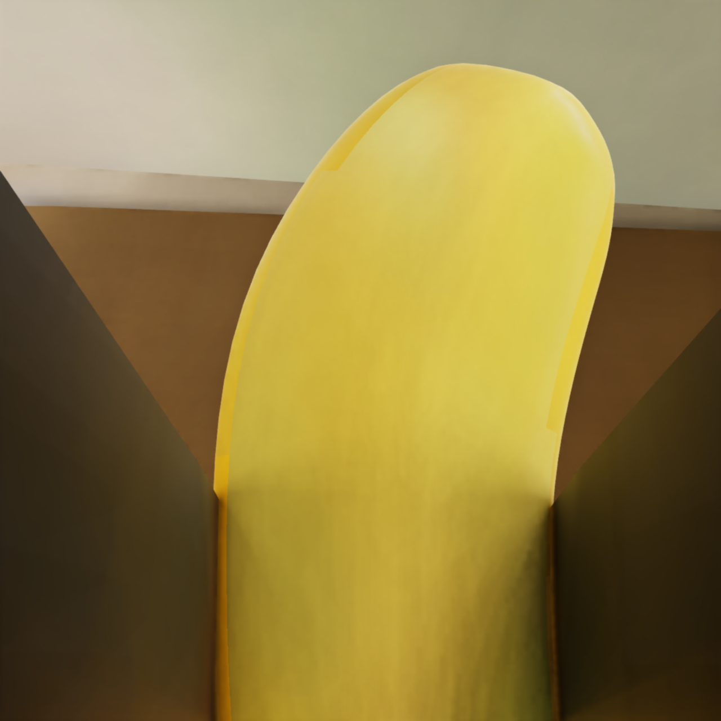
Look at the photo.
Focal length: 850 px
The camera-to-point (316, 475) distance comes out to 2.6 inches.
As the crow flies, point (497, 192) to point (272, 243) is 0.8 inches.
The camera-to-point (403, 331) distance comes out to 2.6 inches.
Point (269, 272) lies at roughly 2.9 inches from the camera.
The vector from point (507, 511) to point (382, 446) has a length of 0.5 inches.
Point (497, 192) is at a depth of 2.8 inches.
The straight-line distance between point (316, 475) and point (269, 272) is 0.8 inches.
